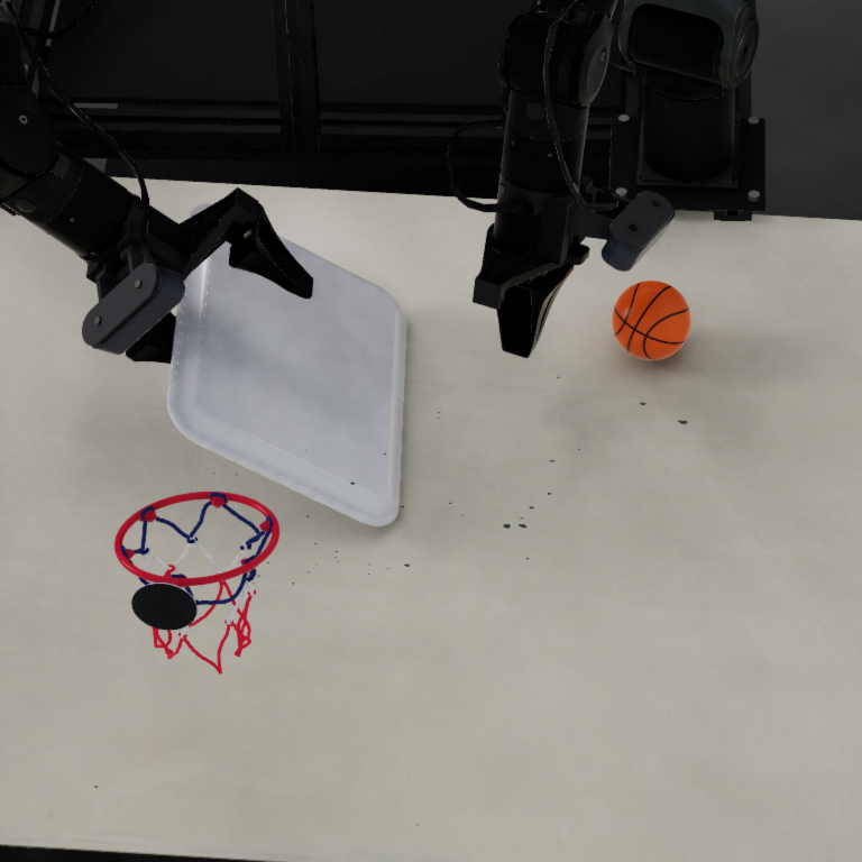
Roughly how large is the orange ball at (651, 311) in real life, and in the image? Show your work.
Physical size ≈ 6.0 cm
Endpoints: (651, 280), (651, 360)
Apparent size = 360 - 280 = 80 px
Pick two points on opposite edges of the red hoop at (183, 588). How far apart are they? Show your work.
Physical size ≈ 10.8 cm
Endpoints: (166, 653), (209, 491)
Apparent size = √((209 - 166)² + (653 - 491)²) = 168 px
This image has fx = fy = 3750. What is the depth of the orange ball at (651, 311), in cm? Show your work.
Depth = focal length × physical size / apparent size = 3750 × 6.0 / 80 = 281.2 cm
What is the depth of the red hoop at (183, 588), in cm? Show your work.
Depth = focal length × physical size / apparent size = 3750 × 10.8 / 168 = 241.1 cm
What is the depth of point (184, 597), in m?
2.305
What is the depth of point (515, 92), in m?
2.625
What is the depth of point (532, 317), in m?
2.709
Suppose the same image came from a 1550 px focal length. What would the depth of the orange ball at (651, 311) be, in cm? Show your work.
Depth = focal length × physical size / apparent size = 1550 × 6.0 / 80 = 116.2 cm
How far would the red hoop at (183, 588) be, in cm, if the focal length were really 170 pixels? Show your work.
Depth = focal length × physical size / apparent size = 170 × 10.8 / 168 = 10.9 cm
